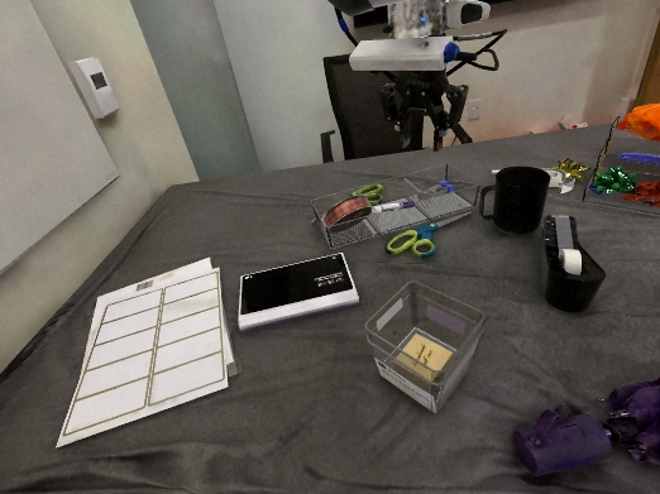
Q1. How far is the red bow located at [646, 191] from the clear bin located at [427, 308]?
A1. Approximately 540 millimeters.

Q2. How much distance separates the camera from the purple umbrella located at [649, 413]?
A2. Approximately 347 millimeters.

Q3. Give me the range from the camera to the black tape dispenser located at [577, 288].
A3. Approximately 469 millimeters.

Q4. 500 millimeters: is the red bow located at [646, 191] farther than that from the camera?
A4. Yes.

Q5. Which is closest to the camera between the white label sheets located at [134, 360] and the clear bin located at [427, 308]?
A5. The clear bin.

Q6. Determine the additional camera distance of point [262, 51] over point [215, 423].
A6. Approximately 1482 millimeters.

